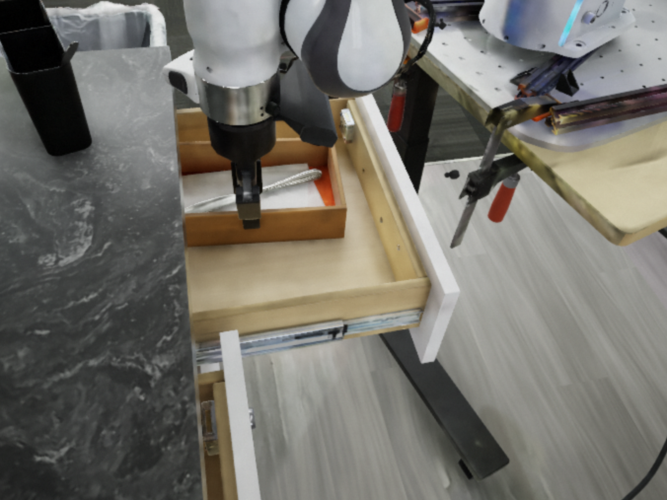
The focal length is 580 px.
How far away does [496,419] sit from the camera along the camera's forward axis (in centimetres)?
140.7

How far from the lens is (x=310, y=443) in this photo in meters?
1.34

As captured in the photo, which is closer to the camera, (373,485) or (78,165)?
(78,165)

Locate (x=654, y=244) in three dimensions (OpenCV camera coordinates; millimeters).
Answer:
(1016, -19, 1813)

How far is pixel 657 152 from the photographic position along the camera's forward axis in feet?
2.29

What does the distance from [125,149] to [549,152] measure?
50.6cm

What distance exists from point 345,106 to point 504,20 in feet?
0.87

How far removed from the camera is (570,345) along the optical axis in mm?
1554

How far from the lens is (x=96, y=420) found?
469 mm

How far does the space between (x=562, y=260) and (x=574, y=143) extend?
45.18 inches

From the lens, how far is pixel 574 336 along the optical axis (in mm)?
1573

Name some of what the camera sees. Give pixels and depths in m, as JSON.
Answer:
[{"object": "orange napkin", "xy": [325, 186], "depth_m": 0.859}, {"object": "black utensil holder", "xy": [39, 74], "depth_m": 0.588}]

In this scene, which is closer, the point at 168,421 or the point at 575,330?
the point at 168,421

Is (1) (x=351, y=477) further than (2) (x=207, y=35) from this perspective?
Yes

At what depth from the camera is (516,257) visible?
1.75 meters

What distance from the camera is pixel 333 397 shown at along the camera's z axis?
1421 mm

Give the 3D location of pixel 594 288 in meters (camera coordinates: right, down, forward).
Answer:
(0.766, 0.113, 1.685)

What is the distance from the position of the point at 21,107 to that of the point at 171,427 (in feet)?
1.59
